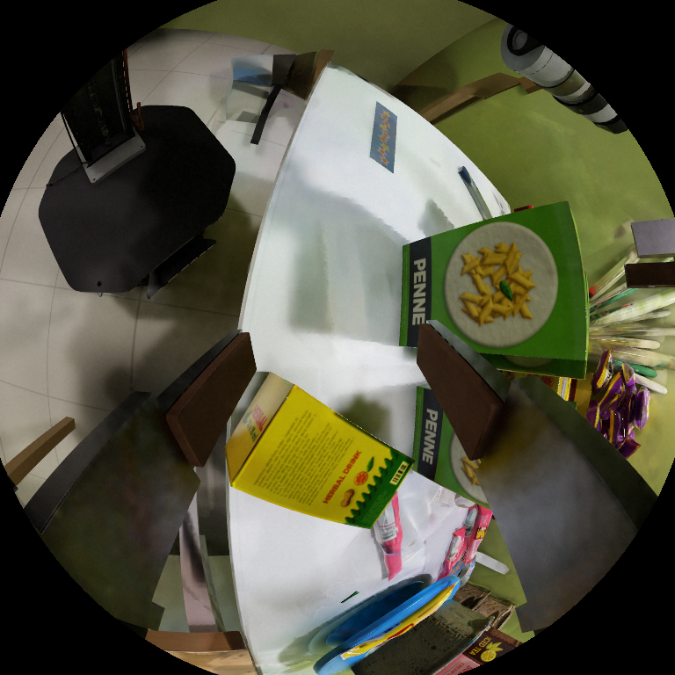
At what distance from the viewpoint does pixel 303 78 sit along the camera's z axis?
1.887ft

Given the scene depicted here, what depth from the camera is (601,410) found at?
8.33 inches

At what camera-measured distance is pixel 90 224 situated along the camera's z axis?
32.6 centimetres

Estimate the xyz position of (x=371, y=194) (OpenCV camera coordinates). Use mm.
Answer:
(30, -127, 193)

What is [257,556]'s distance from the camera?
147 mm

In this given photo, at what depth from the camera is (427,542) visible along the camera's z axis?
0.272 metres

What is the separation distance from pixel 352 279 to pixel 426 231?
0.374 feet

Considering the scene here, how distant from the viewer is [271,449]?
0.357 feet

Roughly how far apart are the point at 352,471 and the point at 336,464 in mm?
14

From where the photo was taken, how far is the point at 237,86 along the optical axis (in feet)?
1.744

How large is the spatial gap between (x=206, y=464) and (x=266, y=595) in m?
0.780

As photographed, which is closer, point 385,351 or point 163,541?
point 163,541

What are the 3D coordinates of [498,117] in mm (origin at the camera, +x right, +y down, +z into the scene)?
(573, -782, 487)

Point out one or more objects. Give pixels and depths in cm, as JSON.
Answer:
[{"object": "yellow box", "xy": [358, 467], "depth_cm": 13.4}, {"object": "plastic-wrapped sticks", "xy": [602, 319], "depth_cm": 25.1}, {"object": "pink snack bar", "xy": [446, 565], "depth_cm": 30.7}, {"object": "yellow snack bar", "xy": [446, 591], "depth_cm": 21.1}, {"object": "green box", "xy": [519, 289], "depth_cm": 11.7}]

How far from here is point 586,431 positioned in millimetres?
19

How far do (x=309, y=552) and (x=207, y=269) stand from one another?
0.856 meters

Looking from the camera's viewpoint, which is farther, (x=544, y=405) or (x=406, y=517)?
(x=406, y=517)

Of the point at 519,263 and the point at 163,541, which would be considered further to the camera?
the point at 519,263
